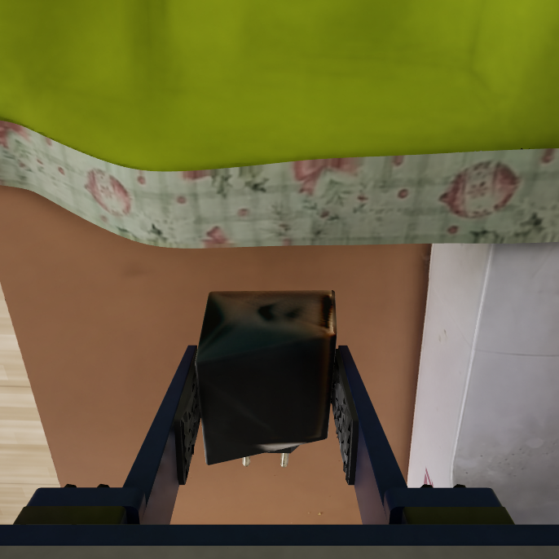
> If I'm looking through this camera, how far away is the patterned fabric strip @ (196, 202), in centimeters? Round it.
21 cm.
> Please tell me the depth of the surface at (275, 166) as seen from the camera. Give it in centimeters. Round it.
20 cm.
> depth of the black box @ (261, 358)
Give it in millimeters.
180 mm.
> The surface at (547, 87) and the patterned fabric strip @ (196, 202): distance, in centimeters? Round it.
14 cm.
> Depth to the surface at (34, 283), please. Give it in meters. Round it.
0.31 m.
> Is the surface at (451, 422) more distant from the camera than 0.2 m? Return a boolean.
True
